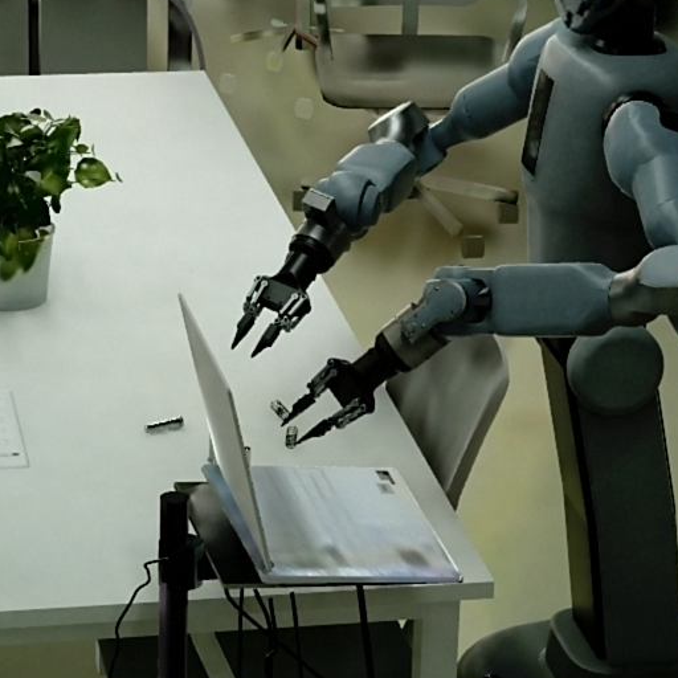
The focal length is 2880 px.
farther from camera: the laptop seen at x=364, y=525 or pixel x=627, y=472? Pixel x=627, y=472
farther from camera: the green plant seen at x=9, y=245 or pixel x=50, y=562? The green plant seen at x=9, y=245
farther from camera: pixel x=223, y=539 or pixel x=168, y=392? Pixel x=168, y=392
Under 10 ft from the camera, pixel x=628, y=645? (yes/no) No
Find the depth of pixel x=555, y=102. ~13.5 ft
